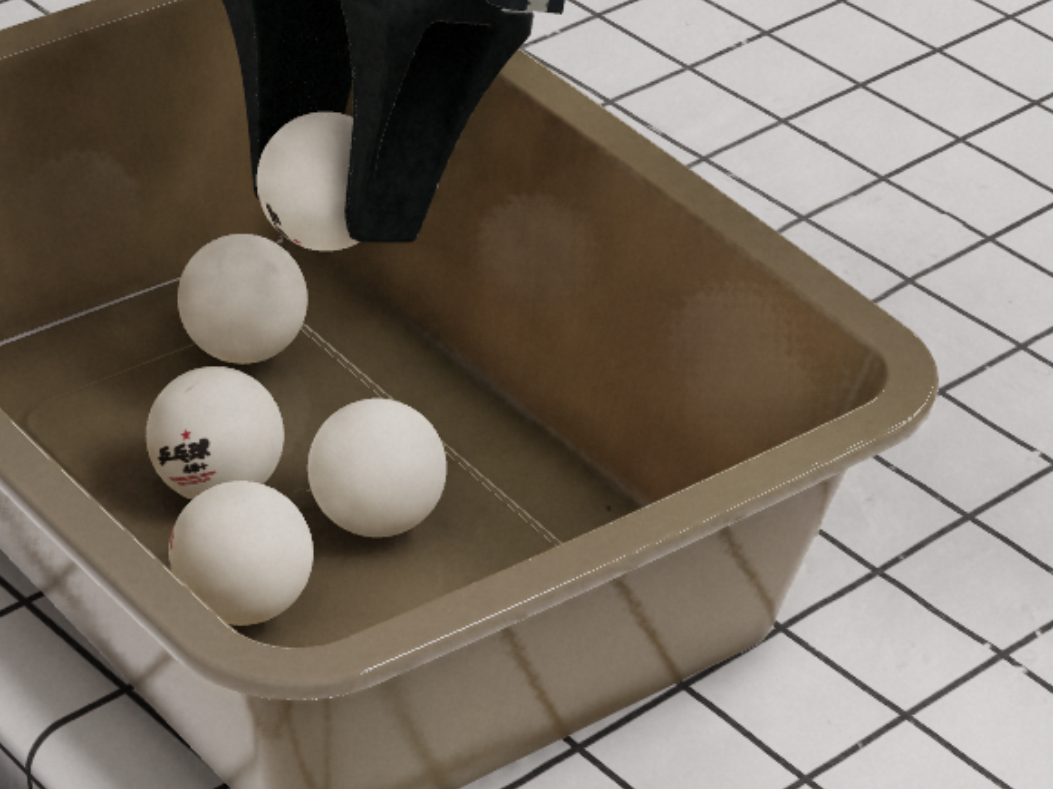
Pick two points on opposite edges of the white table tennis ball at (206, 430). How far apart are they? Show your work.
Physical span ≈ 3.9 cm
Endpoints: (147, 443), (280, 415)
Span in pixels = √((280 - 147)² + (443 - 415)²) = 136 px
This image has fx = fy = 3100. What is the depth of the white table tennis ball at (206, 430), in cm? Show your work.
Distance = focal length × physical span / span in pixels = 3100 × 3.9 / 136 = 88.9 cm
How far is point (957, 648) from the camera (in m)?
0.865
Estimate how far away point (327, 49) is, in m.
0.897
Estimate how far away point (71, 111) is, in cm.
94.6
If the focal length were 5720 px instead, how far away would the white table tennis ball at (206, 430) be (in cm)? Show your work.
Distance = focal length × physical span / span in pixels = 5720 × 3.9 / 136 = 164.0 cm
